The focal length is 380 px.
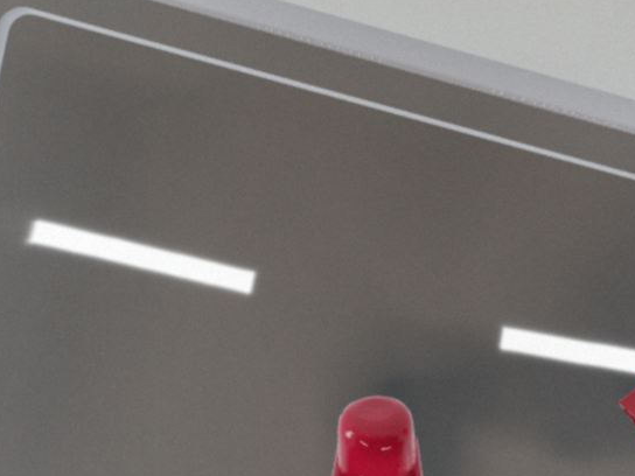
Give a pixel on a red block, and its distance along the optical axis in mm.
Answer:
[382,436], 126 mm

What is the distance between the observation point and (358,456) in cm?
12.8

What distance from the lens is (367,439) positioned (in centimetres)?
12.7

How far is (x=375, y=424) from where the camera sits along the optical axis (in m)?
0.130

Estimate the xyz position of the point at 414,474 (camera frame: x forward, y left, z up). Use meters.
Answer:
(0.130, -0.036, -0.080)

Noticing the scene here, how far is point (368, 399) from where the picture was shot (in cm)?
14.6

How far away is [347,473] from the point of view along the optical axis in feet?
0.434

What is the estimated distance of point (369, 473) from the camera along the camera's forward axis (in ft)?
0.416

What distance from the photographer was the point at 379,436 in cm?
12.6

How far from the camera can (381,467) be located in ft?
0.414
